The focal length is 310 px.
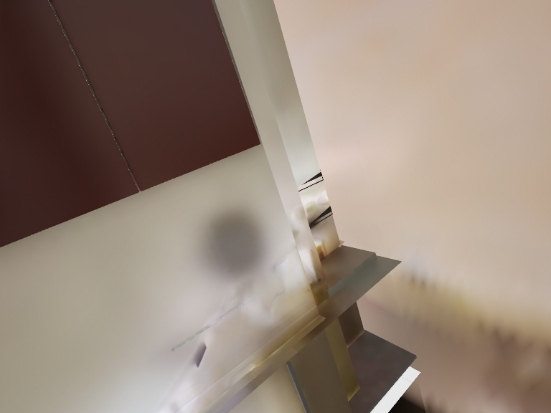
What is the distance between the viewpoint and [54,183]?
77.3cm

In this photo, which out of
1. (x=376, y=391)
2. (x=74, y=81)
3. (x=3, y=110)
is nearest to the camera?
(x=3, y=110)

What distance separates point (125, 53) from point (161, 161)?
1.001 ft

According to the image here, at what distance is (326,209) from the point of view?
1795 millimetres

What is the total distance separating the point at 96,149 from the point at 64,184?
119 mm

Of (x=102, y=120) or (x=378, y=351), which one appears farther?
(x=378, y=351)

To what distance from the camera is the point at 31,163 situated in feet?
2.444

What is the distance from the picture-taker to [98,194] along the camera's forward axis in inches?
32.56

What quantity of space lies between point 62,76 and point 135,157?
0.835ft

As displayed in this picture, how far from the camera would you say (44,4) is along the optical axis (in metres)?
0.741

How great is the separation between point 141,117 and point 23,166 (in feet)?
1.010

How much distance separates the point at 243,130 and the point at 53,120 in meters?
0.532

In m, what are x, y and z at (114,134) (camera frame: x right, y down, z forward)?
(-0.442, -0.198, 0.840)

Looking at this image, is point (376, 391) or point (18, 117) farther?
point (376, 391)

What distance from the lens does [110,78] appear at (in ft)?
2.711

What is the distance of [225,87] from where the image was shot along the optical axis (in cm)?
100.8

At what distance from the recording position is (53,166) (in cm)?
76.9

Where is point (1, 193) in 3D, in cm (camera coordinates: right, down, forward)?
(-64.3, -2.9, 71.9)

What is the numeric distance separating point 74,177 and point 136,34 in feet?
1.412

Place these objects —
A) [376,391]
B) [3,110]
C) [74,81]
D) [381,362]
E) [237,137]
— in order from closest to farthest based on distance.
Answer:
1. [3,110]
2. [74,81]
3. [237,137]
4. [376,391]
5. [381,362]

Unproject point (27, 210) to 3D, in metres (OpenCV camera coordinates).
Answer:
(-0.605, 0.010, 0.746)

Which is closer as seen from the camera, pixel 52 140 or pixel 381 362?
pixel 52 140

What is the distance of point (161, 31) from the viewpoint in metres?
0.890
